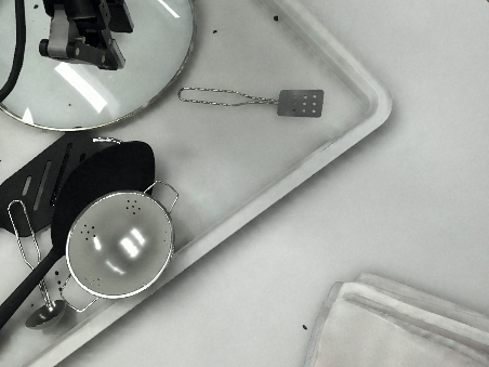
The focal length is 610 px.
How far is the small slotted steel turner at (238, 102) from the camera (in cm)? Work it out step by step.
True size ~ 14.1 cm
Endpoints: (182, 101), (322, 104)
Size in pixels = sqrt((322 - 182)**2 + (104 - 101)**2) = 140 px
Distance from the camera = focal length * true size / size in pixels = 610 * 14.1 / 140 = 61.4 cm
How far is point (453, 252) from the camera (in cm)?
54.4
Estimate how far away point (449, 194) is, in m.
0.567
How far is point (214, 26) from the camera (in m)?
0.659
